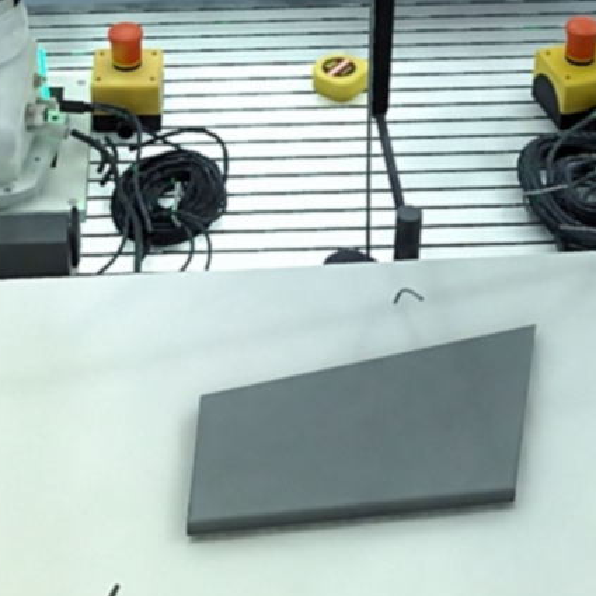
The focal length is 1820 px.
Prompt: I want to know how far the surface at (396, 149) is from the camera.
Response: Roughly 1.91 metres.

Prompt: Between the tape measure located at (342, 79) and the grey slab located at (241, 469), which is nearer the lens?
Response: The grey slab is closer.

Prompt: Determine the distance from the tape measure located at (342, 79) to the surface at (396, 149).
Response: About 0.11 metres apart.

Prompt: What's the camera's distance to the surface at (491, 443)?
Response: The camera is 1.40 metres from the surface at (491, 443).

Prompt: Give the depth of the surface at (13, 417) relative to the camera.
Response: Looks like 1.44 metres.

